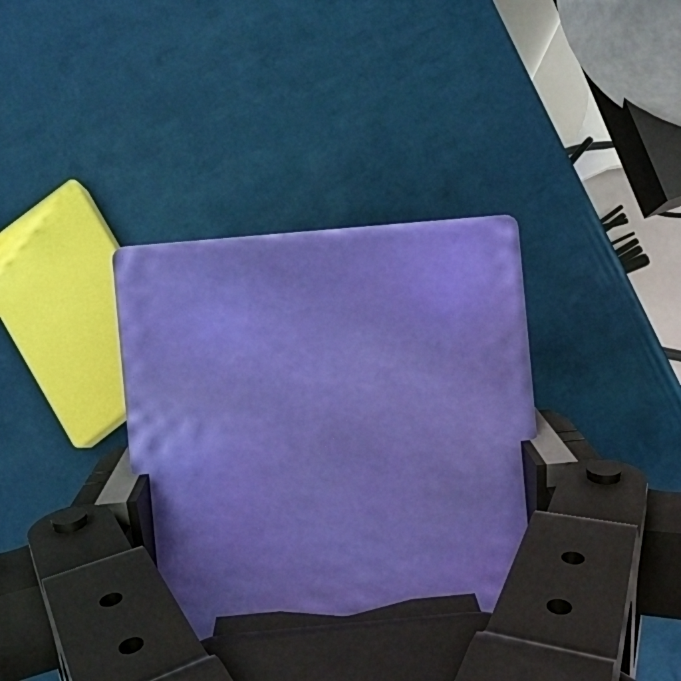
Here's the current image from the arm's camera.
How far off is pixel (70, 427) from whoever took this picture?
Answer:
Roughly 319 millimeters
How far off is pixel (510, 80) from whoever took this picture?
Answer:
Roughly 353 millimeters
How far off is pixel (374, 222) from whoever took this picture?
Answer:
Roughly 346 millimeters
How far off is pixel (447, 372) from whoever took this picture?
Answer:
Roughly 125 millimeters
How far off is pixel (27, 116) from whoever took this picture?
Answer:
Roughly 357 millimeters
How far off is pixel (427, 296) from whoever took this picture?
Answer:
Roughly 125 millimeters
